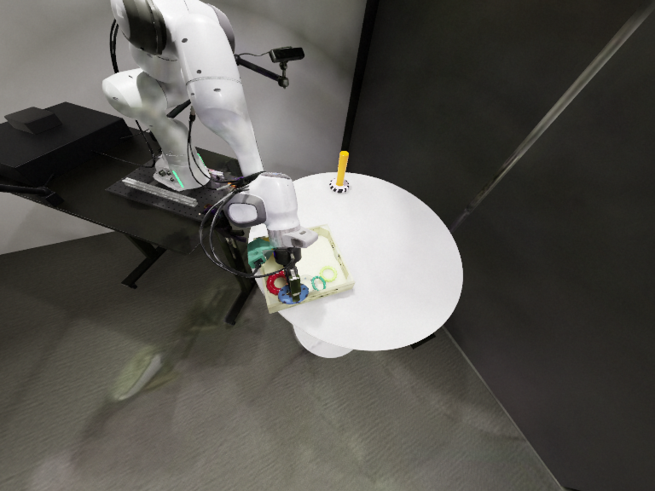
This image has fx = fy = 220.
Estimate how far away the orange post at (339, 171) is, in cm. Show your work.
Actual size ≈ 18.1 cm
Edge pixels: (339, 153), (339, 192)
Size in the image = 192 - 153 = 39 px
Distance from the camera = focal length · actual size / size in the image = 220 · 18.1 / 39 = 102.1 cm
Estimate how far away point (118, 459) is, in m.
1.18
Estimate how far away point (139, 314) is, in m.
1.63
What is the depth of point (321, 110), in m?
1.98
